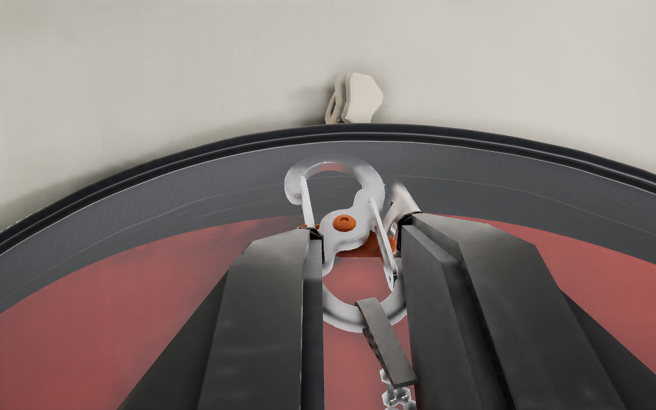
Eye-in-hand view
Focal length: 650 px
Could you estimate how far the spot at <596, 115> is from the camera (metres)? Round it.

Approximately 0.13 metres.

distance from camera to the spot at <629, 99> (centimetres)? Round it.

13 centimetres or so.

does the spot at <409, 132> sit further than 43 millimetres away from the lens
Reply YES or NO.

YES

